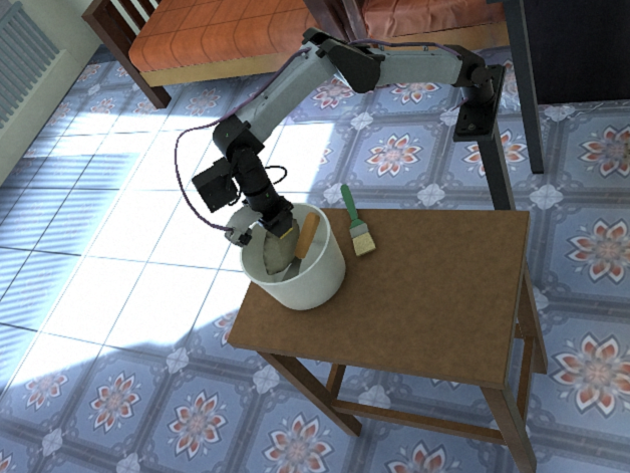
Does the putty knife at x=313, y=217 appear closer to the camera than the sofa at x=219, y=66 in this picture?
Yes.
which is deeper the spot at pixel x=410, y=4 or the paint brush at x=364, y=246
spot at pixel x=410, y=4
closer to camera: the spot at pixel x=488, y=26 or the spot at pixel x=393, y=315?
spot at pixel x=393, y=315
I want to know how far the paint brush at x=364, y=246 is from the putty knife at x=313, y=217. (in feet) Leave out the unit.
0.4
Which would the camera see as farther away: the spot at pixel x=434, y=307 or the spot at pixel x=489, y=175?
spot at pixel x=489, y=175
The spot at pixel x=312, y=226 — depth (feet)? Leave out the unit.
3.9
